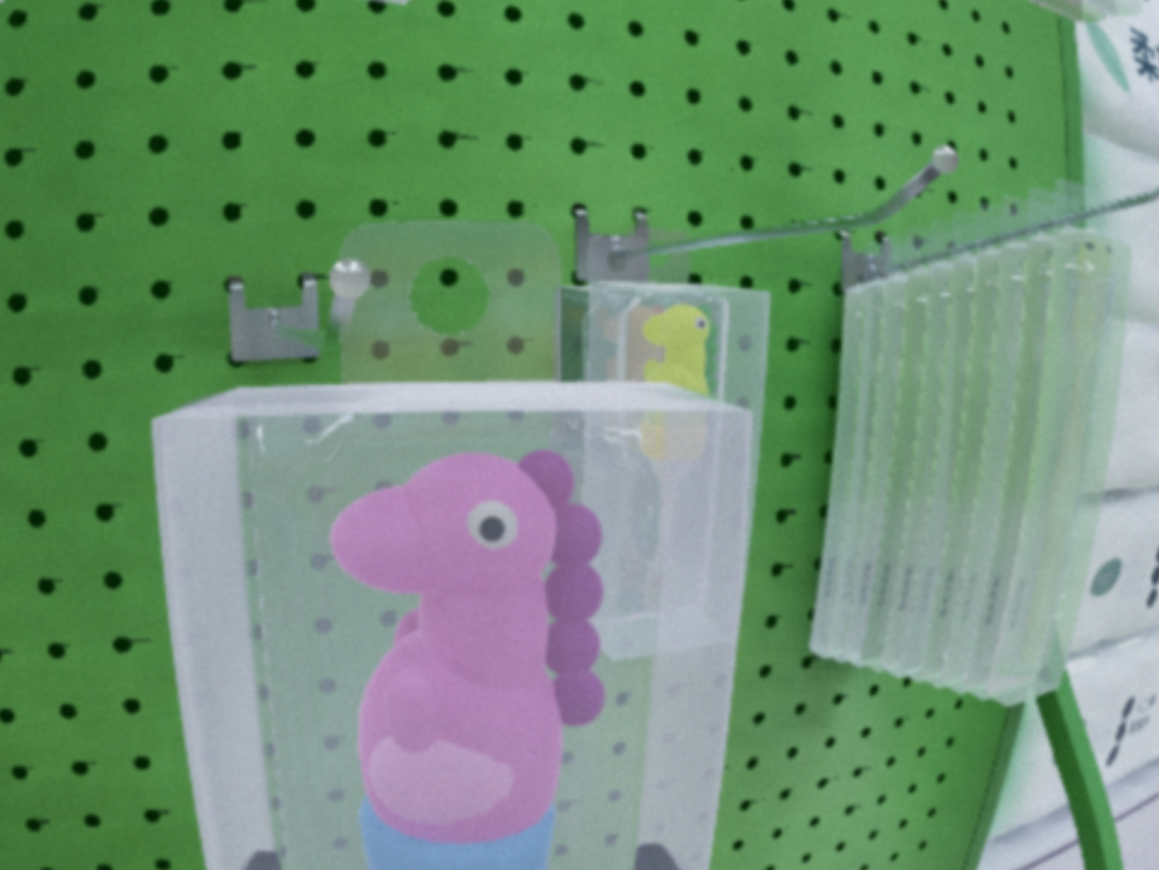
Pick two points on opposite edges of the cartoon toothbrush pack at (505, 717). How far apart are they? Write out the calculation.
Actual span ≈ 5.0 cm
Edge pixels: (182, 717), (728, 717)
Span in pixels = 728 - 182 = 546 px
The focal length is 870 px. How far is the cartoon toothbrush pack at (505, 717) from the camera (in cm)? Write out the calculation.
Distance from the camera = focal length × actual span / span in pixels = 870 × 5.0 / 546 = 8.0 cm
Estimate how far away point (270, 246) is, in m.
0.28
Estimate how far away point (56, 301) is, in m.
0.26
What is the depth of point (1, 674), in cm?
28.8
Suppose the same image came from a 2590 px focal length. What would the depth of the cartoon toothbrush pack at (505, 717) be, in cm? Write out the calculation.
Distance from the camera = focal length × actual span / span in pixels = 2590 × 5.0 / 546 = 23.7 cm
